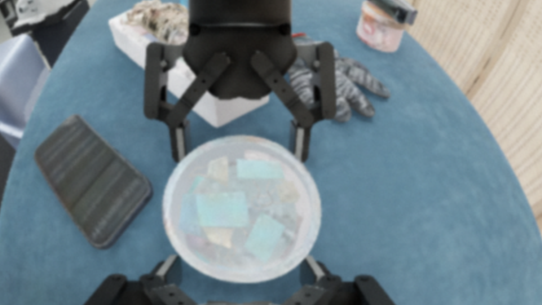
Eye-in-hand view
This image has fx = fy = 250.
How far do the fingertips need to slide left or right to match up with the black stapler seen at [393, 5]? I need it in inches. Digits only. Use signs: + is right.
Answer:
9.5
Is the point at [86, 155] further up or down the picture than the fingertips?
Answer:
up
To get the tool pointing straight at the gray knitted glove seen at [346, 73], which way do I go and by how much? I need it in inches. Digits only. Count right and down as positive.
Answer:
(5.4, -7.5)
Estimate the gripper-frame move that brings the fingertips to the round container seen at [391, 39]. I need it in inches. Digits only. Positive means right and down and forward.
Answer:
(9.8, -10.7, 6.3)
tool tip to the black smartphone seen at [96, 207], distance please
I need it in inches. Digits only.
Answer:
5.6
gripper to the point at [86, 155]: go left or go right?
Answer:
left
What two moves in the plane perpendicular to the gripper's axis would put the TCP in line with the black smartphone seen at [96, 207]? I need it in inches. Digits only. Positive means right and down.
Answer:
(-5.3, -1.3)
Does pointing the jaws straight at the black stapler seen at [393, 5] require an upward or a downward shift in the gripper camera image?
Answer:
up
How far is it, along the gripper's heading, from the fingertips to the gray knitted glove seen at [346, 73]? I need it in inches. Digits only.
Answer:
4.8
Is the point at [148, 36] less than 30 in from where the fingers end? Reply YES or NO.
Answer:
YES
